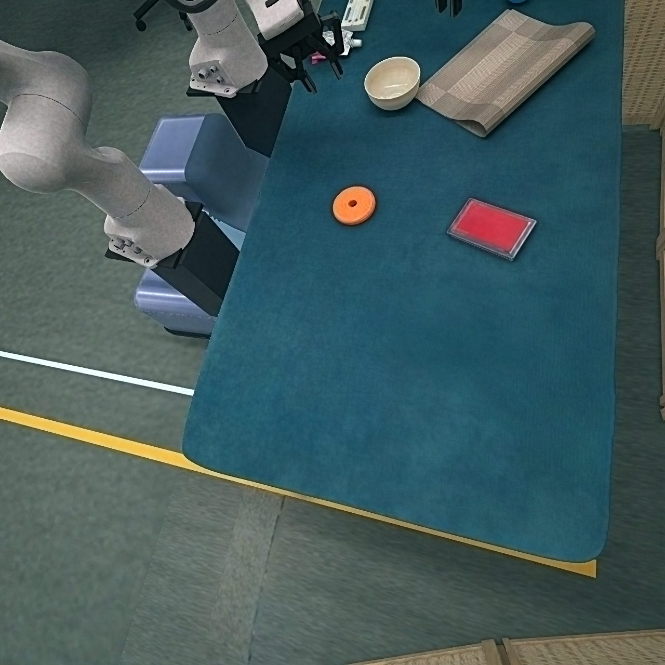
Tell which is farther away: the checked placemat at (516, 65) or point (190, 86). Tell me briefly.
point (190, 86)
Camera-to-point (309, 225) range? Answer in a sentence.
It's roughly 959 mm from the lens.
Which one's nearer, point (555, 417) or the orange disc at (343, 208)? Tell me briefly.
Looks like point (555, 417).
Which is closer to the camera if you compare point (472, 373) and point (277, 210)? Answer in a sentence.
Point (472, 373) is in front.
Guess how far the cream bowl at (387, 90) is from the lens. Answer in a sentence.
I'd estimate 1025 mm.
